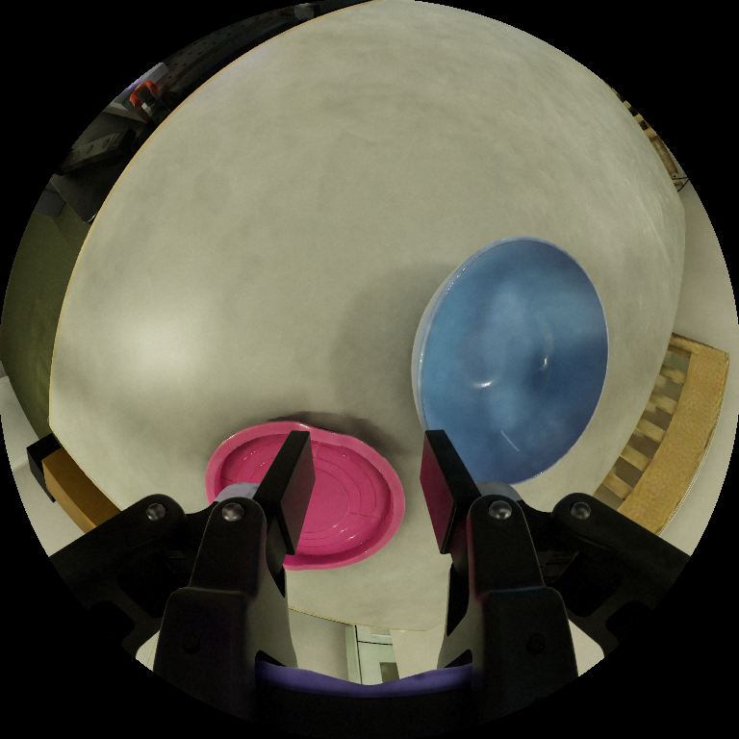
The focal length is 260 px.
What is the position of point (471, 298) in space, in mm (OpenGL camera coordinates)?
(73, 51, -169)

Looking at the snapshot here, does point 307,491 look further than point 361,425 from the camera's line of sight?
No

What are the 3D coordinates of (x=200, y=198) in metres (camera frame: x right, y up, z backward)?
(-0.136, 0.138, -0.142)

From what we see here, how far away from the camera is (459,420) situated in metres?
0.180

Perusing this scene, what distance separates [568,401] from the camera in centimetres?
15.6

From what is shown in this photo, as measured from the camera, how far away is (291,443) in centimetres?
7.6

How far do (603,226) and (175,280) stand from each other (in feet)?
1.462

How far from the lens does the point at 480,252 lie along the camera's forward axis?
103 mm

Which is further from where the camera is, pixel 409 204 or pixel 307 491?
pixel 409 204

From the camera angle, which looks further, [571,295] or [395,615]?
[395,615]

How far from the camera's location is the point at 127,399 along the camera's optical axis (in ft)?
0.549

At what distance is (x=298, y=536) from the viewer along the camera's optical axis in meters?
0.060

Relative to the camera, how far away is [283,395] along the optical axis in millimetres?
183

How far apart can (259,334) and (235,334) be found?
0.064 feet

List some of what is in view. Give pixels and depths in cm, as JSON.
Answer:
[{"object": "wooden chair", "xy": [643, 465], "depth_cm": 23.6}, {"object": "blue bowl", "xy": [519, 302], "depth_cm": 17.0}]

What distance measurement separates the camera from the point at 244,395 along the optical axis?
0.180m

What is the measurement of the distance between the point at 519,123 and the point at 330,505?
43.3 cm

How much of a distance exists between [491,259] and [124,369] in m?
0.309
